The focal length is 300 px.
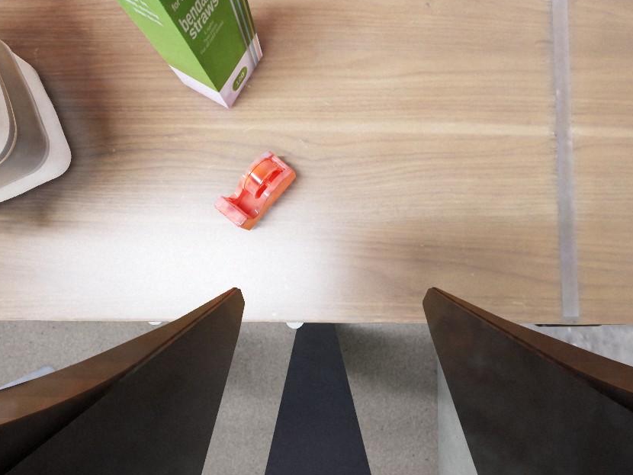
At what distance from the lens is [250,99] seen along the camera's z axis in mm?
334

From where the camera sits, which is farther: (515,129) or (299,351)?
(299,351)

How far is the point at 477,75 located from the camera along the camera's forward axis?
0.34 m

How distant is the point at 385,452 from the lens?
1.17m

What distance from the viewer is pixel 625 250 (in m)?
0.33

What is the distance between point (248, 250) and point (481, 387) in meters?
0.28

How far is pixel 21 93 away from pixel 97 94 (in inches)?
2.60

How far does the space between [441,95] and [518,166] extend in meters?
0.12

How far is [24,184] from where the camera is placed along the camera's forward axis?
31.2cm

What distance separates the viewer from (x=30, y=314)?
0.33 meters

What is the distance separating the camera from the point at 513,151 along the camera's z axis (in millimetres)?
333

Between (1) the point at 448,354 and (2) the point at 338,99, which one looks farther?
(2) the point at 338,99

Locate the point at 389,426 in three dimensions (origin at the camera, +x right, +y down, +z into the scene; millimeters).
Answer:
(291, 750, 1176)

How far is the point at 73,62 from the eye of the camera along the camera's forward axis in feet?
1.10

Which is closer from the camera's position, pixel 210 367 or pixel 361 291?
pixel 210 367

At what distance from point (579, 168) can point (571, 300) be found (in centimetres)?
15.0

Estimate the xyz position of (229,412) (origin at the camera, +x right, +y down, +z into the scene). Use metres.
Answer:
(-0.342, 0.686, 1.176)
